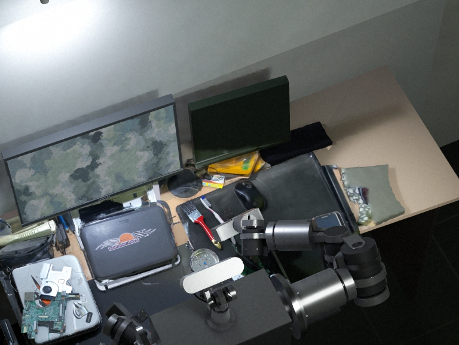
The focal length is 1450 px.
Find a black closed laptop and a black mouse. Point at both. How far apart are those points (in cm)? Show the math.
Black closed laptop: at (127, 255), depth ≈ 438.1 cm
Black mouse: at (248, 191), depth ≈ 449.5 cm
Difference across the image ≈ 41.4 cm
Depth difference = 449.5 - 438.1 = 11.4 cm
Total distance = √(difference across the image² + depth difference²) = √(41.4² + 11.4²) = 42.9 cm
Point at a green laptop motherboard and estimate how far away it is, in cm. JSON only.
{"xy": [31, 317], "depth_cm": 425.9}
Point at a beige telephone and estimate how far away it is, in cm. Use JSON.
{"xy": [48, 230], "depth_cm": 437.6}
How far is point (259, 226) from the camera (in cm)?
412.1
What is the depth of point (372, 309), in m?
5.161
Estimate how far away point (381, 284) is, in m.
3.734
